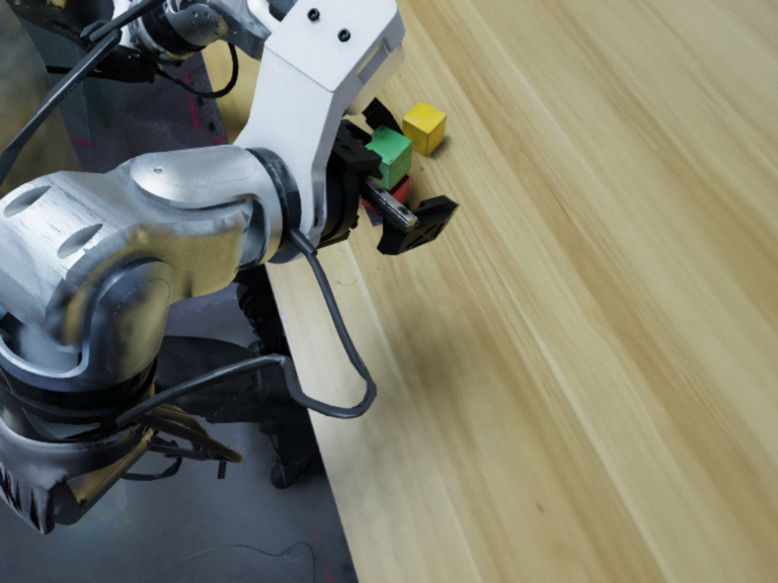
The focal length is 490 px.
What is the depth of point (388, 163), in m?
0.47
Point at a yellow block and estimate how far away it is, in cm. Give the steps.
Location: (417, 130)
Edges: (408, 113), (440, 141)
Size in pixels = √((440 - 408)² + (141 - 113)²) = 43 px
Actual size ≈ 5.4 cm
Depth = focal length × actual size / size in pixels = 490 × 5.4 / 43 = 61.5 cm
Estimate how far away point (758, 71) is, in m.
0.67
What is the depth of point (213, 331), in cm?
131.3
